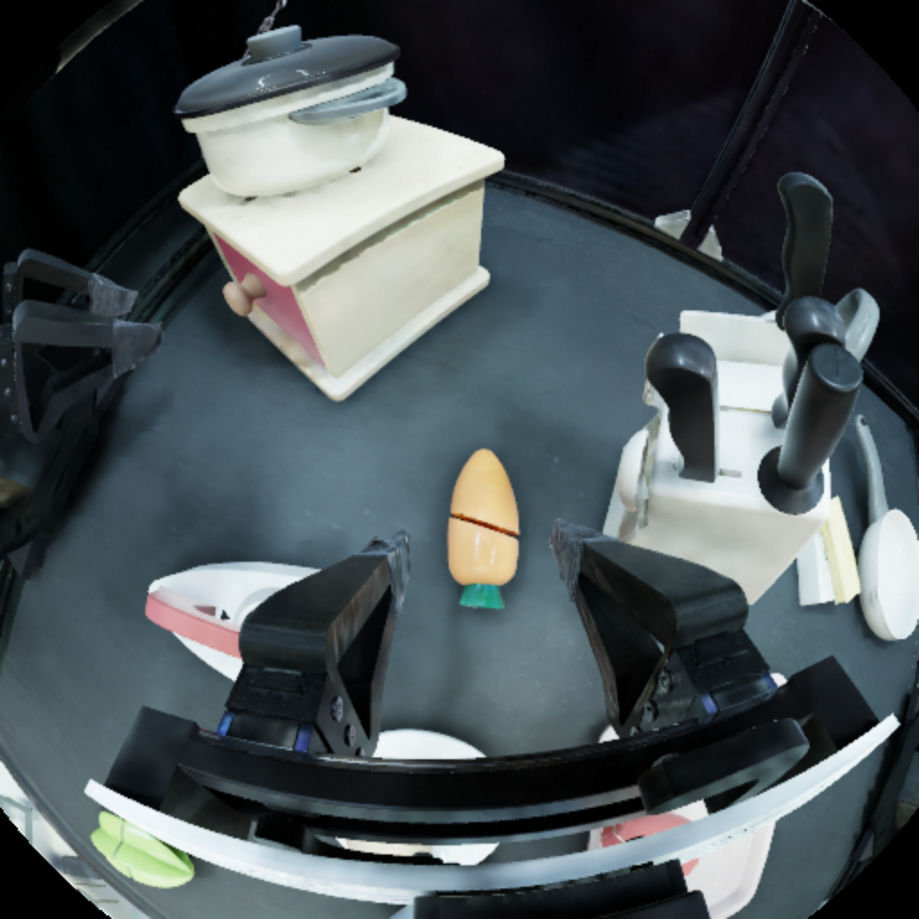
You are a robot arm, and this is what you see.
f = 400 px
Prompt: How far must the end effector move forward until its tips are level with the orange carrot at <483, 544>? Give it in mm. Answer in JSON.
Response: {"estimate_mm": 25}

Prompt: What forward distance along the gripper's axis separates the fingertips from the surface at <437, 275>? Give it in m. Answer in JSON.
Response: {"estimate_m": 0.147}

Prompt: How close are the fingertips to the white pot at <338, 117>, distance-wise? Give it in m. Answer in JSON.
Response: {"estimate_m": 0.182}

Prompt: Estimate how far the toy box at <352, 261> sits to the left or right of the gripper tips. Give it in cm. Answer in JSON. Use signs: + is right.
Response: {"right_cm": -5.8}

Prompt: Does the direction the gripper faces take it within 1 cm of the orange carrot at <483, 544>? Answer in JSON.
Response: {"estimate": false}

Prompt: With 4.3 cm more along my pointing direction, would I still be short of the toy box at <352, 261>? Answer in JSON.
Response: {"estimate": true}

